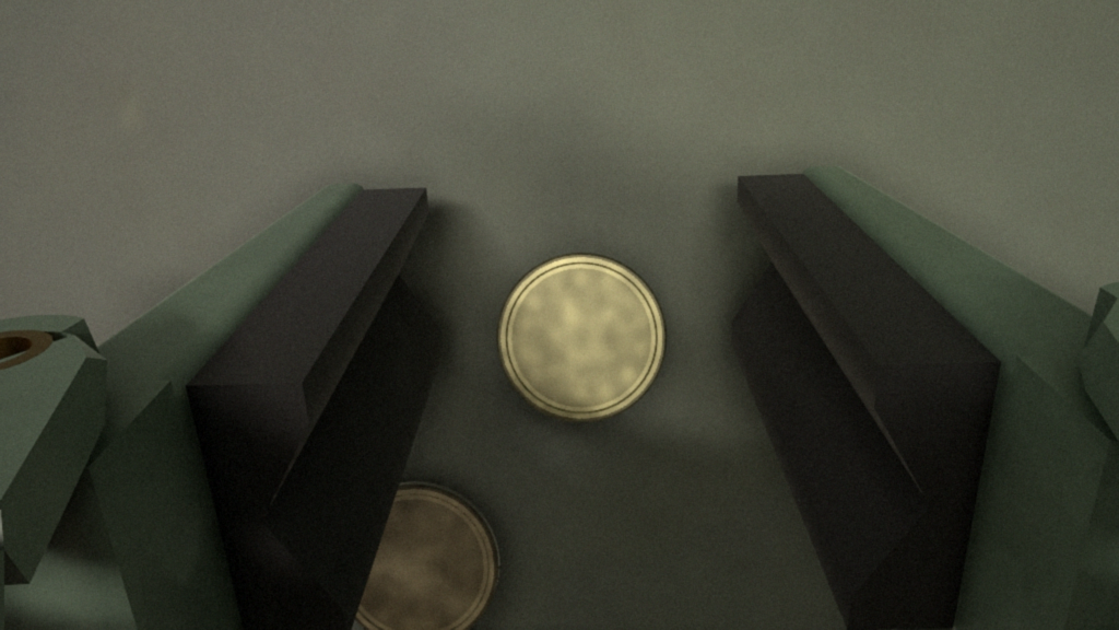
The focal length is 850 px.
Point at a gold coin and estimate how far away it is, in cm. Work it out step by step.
Pixel: (568, 335)
Endpoints: (496, 337), (666, 337)
Apparent size = 666 − 496 = 170 px
Physical size ≈ 2.2 cm
Depth = focal length × physical size / apparent size = 850 × 2.2 / 170 = 11.0 cm
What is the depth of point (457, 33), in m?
0.113
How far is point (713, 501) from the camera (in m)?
0.115
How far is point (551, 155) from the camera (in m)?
0.113
